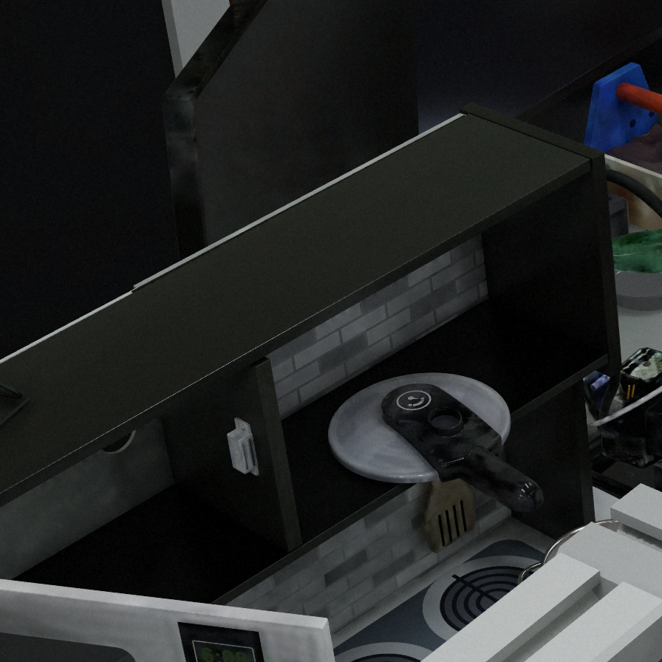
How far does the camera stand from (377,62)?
2220 mm

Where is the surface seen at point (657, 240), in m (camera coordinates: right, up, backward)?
(0.311, 0.086, -2.240)

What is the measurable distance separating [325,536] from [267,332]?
165 millimetres

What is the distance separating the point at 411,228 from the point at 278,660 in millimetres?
405

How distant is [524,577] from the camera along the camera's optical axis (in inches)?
72.71

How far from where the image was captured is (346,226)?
1602mm

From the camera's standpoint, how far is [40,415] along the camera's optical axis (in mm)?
1453

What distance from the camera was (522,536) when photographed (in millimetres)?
1892

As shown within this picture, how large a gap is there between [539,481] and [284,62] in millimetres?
404

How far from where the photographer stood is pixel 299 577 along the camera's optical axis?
1772mm

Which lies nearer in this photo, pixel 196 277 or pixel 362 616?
pixel 196 277

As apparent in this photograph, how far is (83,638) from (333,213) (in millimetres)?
416

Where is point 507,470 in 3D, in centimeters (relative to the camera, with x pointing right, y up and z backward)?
(11.9, -9.4, -158.0)

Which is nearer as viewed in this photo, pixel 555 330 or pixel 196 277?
pixel 196 277

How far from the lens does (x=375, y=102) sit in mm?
2228

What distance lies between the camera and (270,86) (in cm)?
191.1

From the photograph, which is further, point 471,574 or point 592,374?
point 592,374
